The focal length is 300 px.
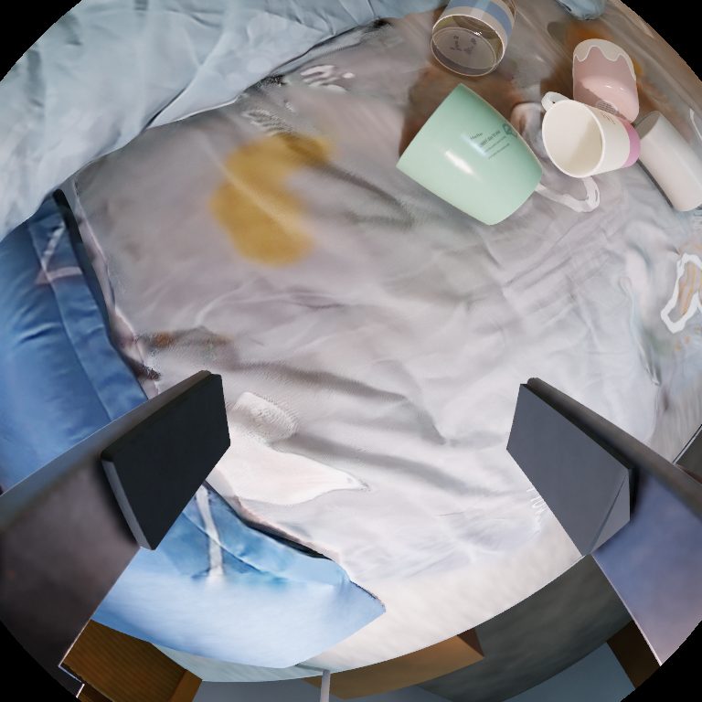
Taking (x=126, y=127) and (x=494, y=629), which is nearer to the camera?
(x=126, y=127)

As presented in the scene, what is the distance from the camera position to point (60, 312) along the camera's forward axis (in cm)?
19.8

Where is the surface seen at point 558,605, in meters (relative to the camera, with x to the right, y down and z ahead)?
(0.904, 1.111, 0.772)

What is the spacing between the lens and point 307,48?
19.0 cm

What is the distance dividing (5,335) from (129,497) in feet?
1.101

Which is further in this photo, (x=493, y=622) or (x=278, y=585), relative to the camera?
(x=493, y=622)

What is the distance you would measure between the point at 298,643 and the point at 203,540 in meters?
0.159

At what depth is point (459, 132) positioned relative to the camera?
15.3 centimetres

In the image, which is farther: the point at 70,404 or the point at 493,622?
the point at 493,622

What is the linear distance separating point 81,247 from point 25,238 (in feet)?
0.324

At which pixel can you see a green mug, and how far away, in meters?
[467, 146], 0.157 meters

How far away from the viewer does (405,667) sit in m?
0.339

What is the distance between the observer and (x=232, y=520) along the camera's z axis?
244 mm

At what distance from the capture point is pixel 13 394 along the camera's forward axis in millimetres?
162

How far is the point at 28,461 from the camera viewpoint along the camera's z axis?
6.46 inches

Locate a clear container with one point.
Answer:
[475, 43]

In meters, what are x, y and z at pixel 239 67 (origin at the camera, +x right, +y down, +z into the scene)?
(-0.102, -0.258, 0.178)

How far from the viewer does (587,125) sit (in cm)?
20.1

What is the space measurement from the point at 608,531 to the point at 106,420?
12.41 inches
